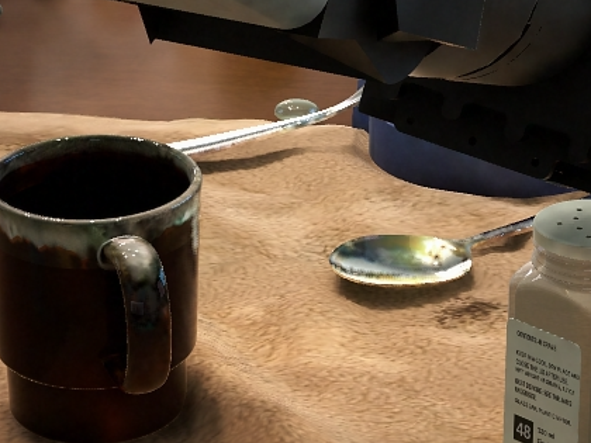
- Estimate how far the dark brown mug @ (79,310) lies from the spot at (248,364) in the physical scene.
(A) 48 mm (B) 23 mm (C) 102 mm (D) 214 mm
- (C)
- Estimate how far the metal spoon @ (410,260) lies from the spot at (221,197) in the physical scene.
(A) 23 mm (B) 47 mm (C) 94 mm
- (C)
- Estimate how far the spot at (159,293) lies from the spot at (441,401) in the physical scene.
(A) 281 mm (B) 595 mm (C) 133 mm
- (C)
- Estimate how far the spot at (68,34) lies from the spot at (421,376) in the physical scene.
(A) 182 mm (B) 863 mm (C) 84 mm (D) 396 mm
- (D)
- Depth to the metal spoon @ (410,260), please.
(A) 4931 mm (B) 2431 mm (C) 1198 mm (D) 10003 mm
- (C)
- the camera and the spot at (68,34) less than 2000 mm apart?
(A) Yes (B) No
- (A)
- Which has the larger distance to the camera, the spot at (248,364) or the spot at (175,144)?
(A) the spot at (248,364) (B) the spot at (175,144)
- (B)
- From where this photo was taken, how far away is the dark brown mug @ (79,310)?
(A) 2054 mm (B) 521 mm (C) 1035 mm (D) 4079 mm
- (C)
